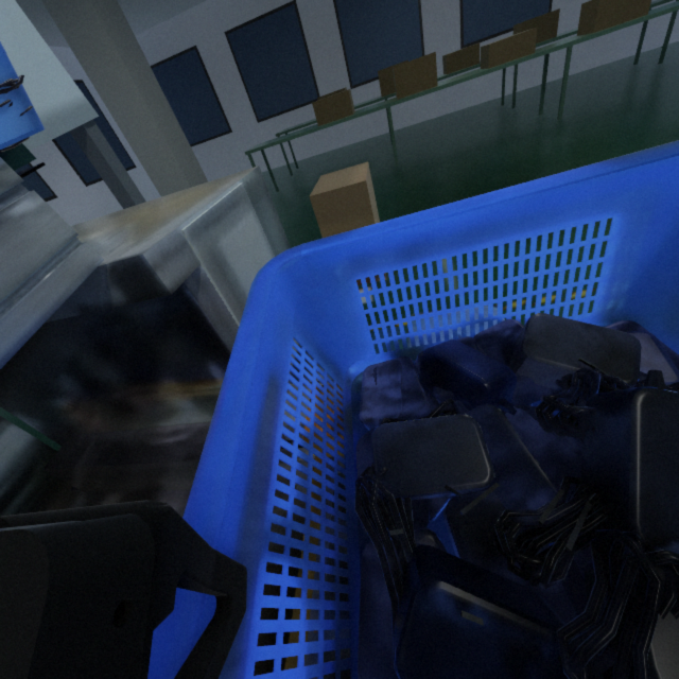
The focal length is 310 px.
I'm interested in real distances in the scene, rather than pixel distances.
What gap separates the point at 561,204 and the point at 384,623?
0.266 meters

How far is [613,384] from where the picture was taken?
6.41 inches

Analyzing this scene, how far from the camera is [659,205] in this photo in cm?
20.4

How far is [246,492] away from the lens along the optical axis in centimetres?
13.3

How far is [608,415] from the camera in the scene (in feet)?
0.419

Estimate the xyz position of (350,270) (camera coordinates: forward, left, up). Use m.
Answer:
(0.240, -0.009, 0.055)

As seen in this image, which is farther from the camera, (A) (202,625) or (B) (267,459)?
(B) (267,459)

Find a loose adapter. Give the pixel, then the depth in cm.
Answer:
(455, 463), 15.4 cm

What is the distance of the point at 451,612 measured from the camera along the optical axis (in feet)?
0.348

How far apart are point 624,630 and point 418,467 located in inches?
3.21

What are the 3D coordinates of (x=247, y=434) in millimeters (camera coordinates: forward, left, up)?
(145, 44, -45)

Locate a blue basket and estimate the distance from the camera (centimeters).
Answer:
(416, 576), 11.6 centimeters

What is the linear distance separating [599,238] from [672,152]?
5.6cm

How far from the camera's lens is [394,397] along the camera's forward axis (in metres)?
0.239

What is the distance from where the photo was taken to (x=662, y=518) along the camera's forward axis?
10.7 centimetres

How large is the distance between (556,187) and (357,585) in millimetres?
284

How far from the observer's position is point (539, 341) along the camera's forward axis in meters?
0.187

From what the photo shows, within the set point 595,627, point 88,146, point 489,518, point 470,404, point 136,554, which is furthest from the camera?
point 88,146

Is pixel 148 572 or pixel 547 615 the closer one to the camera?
pixel 148 572
